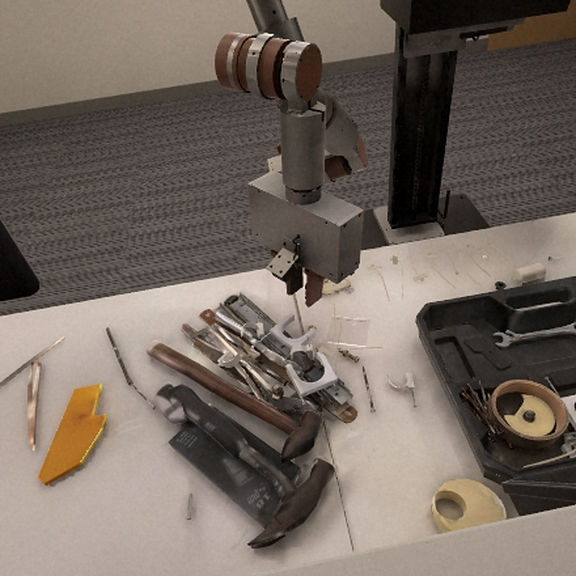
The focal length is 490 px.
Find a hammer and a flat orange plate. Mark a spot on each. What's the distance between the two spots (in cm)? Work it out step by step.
Hammer: at (187, 401), depth ≈ 65.1 cm
Flat orange plate: at (75, 430), depth ≈ 67.1 cm
Offset in the image plane ≈ 16.5 cm
Depth offset = 67.1 - 65.1 = 2.0 cm
Total distance = √(offset in the image plane² + depth offset²) = √(16.5² + 2.0²) = 16.6 cm
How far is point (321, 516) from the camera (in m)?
0.567
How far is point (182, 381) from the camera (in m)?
0.724
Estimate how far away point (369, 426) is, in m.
0.642
